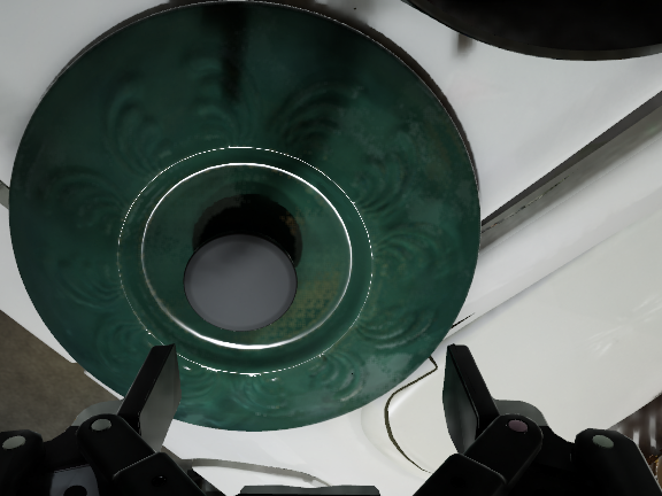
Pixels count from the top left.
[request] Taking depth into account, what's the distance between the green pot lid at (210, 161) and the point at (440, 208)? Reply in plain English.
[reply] The distance is about 0.113m.
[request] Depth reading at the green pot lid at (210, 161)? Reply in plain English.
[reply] Around 0.271m.
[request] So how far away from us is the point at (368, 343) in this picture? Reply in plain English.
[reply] 0.315m or so.
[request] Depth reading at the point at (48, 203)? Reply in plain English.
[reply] I'd say 0.280m.
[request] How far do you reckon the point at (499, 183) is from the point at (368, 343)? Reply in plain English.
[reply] About 0.109m apart.
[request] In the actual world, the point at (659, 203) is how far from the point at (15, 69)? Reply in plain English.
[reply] Straight line: 0.322m.
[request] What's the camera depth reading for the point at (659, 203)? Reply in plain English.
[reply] 0.310m or so.
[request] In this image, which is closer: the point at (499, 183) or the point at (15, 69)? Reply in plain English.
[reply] Going with the point at (15, 69).
